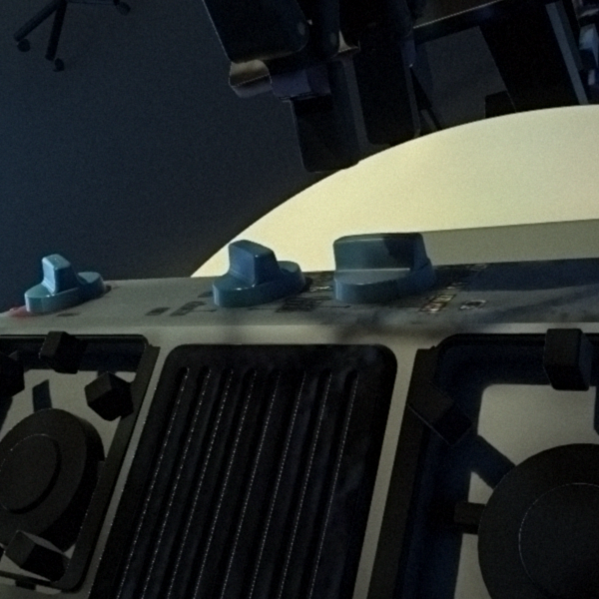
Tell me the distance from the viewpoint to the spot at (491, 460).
about 11.4 inches
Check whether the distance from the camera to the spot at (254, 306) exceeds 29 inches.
no
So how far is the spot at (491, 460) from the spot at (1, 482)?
about 8.5 inches
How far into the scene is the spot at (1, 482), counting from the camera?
about 14.8 inches
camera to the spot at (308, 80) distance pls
about 11.4 inches
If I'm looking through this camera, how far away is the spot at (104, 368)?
about 15.8 inches
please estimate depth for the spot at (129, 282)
about 17.6 inches
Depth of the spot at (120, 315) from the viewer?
about 15.2 inches
